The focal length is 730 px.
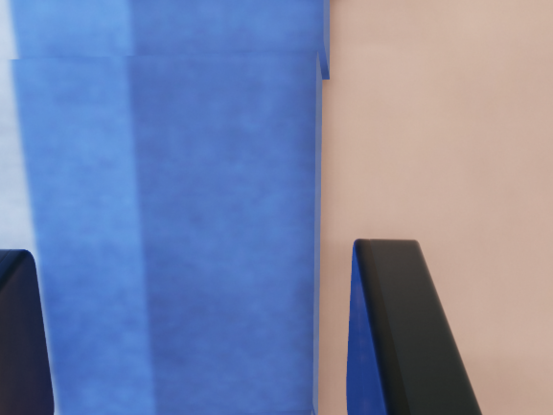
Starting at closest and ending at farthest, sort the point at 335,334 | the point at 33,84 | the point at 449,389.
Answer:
the point at 449,389
the point at 33,84
the point at 335,334

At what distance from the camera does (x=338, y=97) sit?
110 millimetres

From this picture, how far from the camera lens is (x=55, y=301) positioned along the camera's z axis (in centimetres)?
11.3

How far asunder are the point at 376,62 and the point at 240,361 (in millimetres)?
52

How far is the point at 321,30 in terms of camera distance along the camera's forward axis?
3.96 inches

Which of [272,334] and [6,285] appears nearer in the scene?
[6,285]

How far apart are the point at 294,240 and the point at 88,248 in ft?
0.102

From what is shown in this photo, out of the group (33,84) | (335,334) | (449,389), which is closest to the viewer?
(449,389)

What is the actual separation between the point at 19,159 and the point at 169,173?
0.021 meters

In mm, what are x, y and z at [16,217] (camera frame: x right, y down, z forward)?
(-38, 1, 107)

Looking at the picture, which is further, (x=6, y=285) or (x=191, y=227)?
(x=191, y=227)

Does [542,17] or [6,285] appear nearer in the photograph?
[6,285]

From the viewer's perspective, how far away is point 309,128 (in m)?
0.106

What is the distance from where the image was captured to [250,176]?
108mm

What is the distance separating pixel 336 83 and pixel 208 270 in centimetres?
3.5

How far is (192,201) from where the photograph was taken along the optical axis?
10.9cm

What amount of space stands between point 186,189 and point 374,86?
1.26 inches

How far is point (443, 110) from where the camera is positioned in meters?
0.112

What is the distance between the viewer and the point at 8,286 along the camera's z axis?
0.068 m

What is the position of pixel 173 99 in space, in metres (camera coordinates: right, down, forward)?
(-0.014, -0.015, 0.103)

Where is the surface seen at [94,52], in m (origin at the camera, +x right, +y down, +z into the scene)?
(-0.025, -0.021, 0.099)

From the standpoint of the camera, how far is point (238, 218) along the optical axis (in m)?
0.110

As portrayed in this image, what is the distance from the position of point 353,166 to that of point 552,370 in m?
0.055
